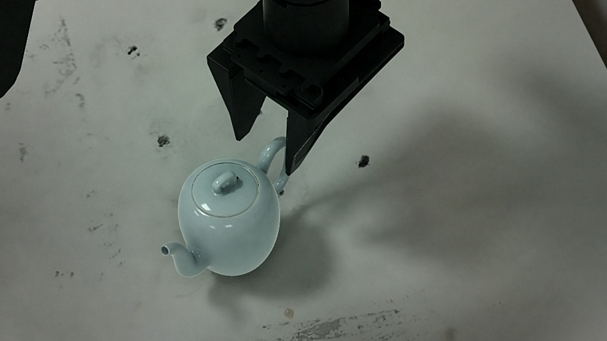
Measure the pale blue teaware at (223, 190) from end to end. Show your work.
Physical size: about 4.6 cm
Edges: (192, 190), (258, 190)
Apparent size = 258 - 192 = 66 px
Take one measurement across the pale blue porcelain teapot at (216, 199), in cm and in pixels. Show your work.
Physical size: about 7.2 cm
Edges: (181, 187), (279, 222)
Apparent size = sqrt((279 - 181)^2 + (222 - 187)^2) = 104 px
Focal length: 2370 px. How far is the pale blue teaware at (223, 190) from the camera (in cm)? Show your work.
Depth = focal length * physical size / apparent size = 2370 * 4.6 / 66 = 165.2 cm
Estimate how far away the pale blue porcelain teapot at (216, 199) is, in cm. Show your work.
Depth = focal length * physical size / apparent size = 2370 * 7.2 / 104 = 164.1 cm
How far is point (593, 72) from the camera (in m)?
1.772
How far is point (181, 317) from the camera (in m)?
1.662
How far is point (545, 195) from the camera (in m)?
1.710
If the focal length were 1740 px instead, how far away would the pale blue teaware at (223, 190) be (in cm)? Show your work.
Depth = focal length * physical size / apparent size = 1740 * 4.6 / 66 = 121.3 cm
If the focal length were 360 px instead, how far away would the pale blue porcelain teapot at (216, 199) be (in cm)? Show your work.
Depth = focal length * physical size / apparent size = 360 * 7.2 / 104 = 24.9 cm
